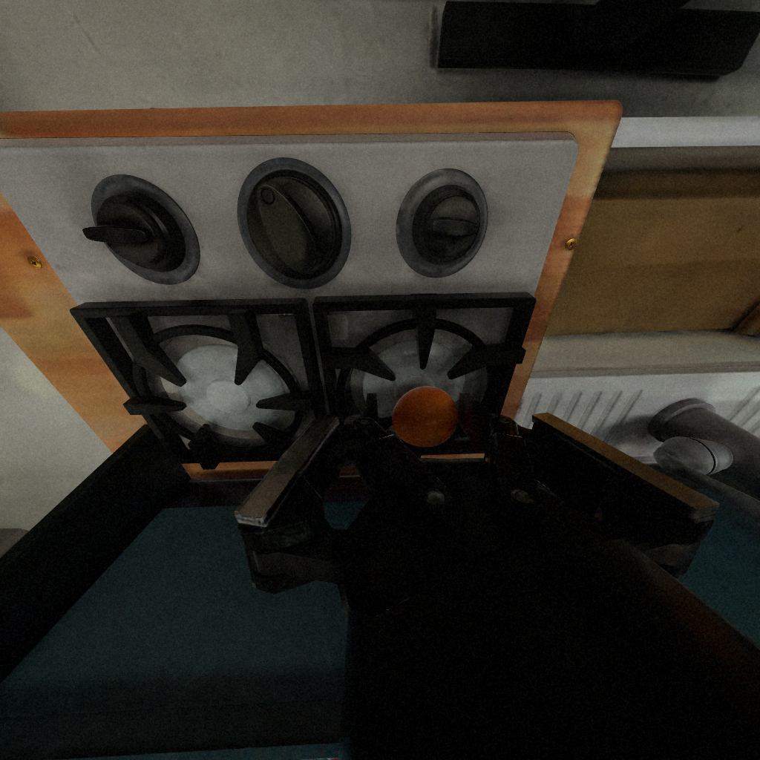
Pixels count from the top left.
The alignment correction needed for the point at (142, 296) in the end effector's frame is 17.2 cm to the left and 7.2 cm up.
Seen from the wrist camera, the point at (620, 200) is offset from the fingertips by 18.6 cm to the right.
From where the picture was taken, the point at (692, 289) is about 26.5 cm away.
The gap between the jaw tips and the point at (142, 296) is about 18.7 cm.
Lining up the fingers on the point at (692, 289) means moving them 32.5 cm to the right and 7.8 cm up.
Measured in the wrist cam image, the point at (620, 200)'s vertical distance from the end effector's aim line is 15.1 cm up.
